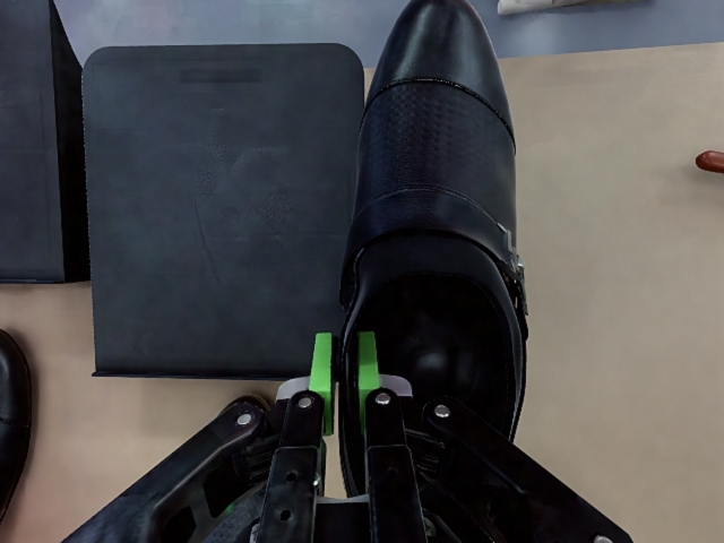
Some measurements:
Q: The shoe brush at pixel [705, 160] — how far ahead of the fingertips along the approach axis?
A: 201 mm or so.
Q: Work out how far left or right the shoe brush at pixel [705, 160] is from the claw.
A: It's 335 mm right.
